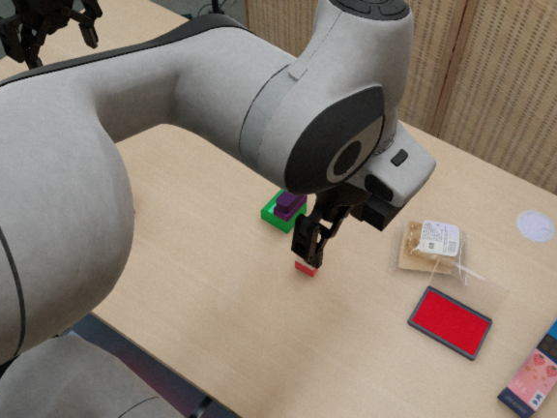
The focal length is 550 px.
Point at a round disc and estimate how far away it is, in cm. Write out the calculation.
Pixel: (542, 229)
Opposite edges: (517, 217), (553, 235)
Size in the image = √((553 - 517)² + (235 - 217)²) = 40 px
Real size ≈ 7.6 cm
Distance from the camera = focal length · real size / size in the image = 550 · 7.6 / 40 = 104.5 cm
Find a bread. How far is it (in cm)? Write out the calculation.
Pixel: (413, 253)
Opposite edges: (393, 245), (469, 245)
Size in the image = 469 - 393 = 76 px
Real size ≈ 14.5 cm
Distance from the camera = focal length · real size / size in the image = 550 · 14.5 / 76 = 104.9 cm
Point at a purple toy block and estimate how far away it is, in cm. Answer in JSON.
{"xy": [285, 199], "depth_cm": 98.1}
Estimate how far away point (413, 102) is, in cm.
187.0
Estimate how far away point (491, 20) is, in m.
1.46
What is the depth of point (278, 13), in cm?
212.1
